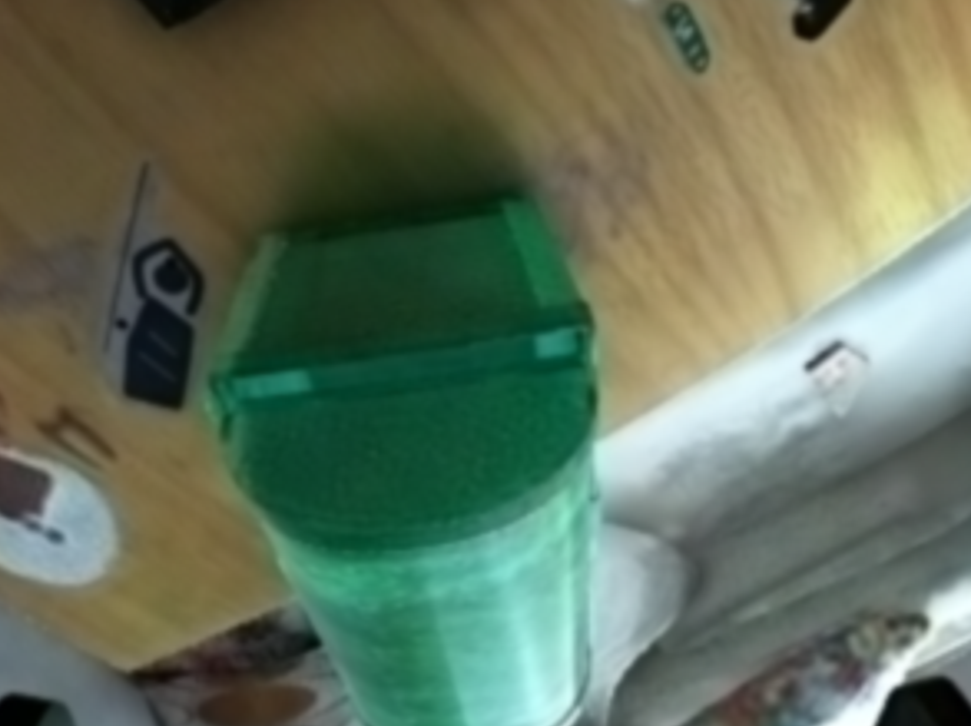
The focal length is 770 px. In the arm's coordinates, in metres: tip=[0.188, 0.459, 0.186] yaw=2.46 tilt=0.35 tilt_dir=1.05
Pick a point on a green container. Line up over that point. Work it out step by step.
Green container: pixel (442, 611)
Where the gripper would land: (422, 156)
Offset right in the image ≈ -0.001 m
Offset up in the image ≈ -0.053 m
Image right, in the arm's axes = (cos(yaw), sin(yaw)) = (cos(2.46), sin(2.46)) = (-0.777, 0.630)
Image up, in the arm's axes = (-sin(yaw), cos(yaw)) = (-0.630, -0.777)
Move = offset right × image right + offset up × image up = -0.001 × (-0.777, 0.630) + (-0.053) × (-0.630, -0.777) = (0.034, 0.041) m
Goal = tip + move = (0.188, 0.459) + (0.034, 0.041) = (0.222, 0.500) m
Length of the move = √(0.034² + 0.041²) = 0.053 m
Lined up before moving (within 0.02 m)? 0.053 ≥ 0.02, so no
